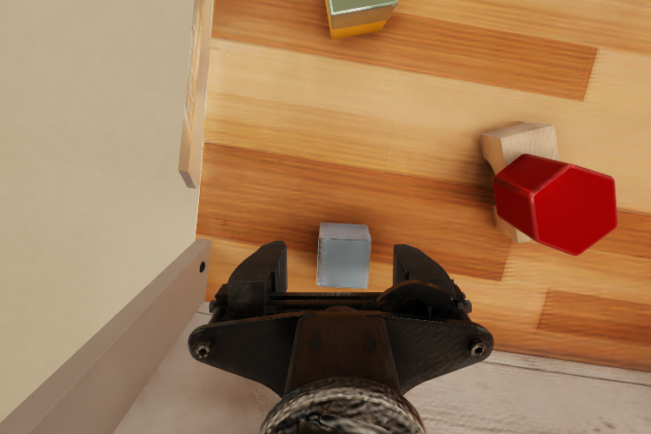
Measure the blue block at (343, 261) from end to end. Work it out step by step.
True span ≈ 3.9 cm
Endpoints: (342, 287), (345, 223)
Span in pixels = √((345 - 342)² + (287 - 223)²) = 64 px
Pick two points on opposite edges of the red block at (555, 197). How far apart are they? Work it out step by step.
True span ≈ 3.7 cm
Endpoints: (541, 244), (567, 162)
Span in pixels = √((567 - 541)² + (244 - 162)²) = 86 px
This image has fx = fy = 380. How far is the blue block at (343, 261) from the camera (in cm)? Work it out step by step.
Distance from the camera = focal length × true span / span in pixels = 380 × 3.9 / 64 = 23.2 cm
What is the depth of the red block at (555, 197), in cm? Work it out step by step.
Distance from the camera = focal length × true span / span in pixels = 380 × 3.7 / 86 = 16.3 cm
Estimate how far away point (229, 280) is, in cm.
14.1
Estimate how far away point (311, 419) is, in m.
0.078
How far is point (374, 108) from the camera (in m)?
0.227
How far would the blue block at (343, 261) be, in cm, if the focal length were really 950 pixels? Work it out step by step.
Distance from the camera = focal length × true span / span in pixels = 950 × 3.9 / 64 = 57.9 cm
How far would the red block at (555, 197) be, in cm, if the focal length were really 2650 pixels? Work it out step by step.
Distance from the camera = focal length × true span / span in pixels = 2650 × 3.7 / 86 = 114.0 cm
